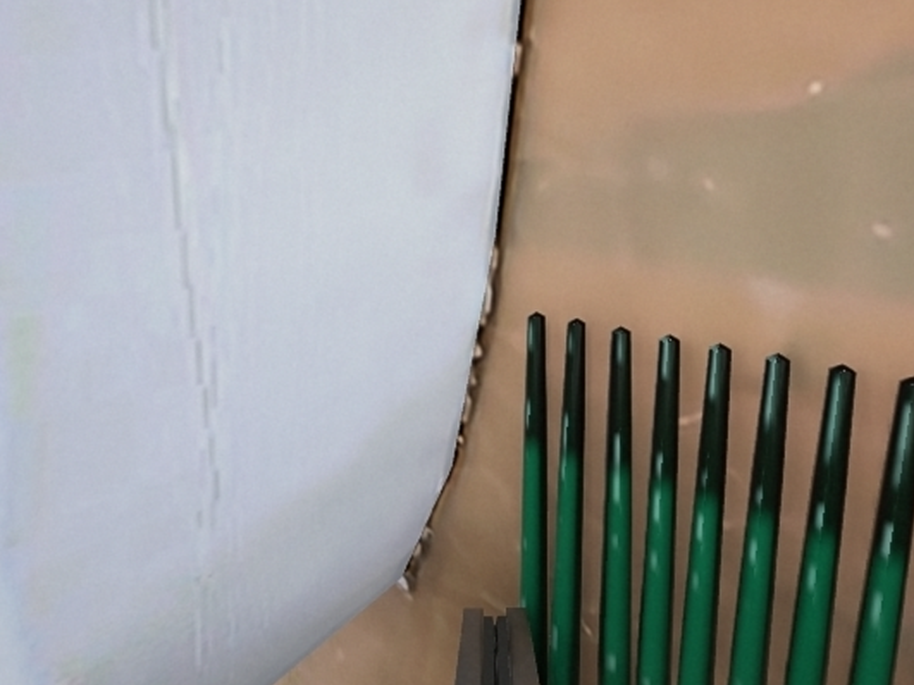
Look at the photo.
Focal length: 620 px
- Per the end effector's camera, does it need to go up or down to point at the point at x=384, y=441?
- Up.
- how far do I still have to push forward to be even with the point at x=532, y=417
[centimeters]
- Around 0.6 cm.
- lateral delta fingertips to the point at x=532, y=417
[centimeters]
- Right: 0.7 cm.
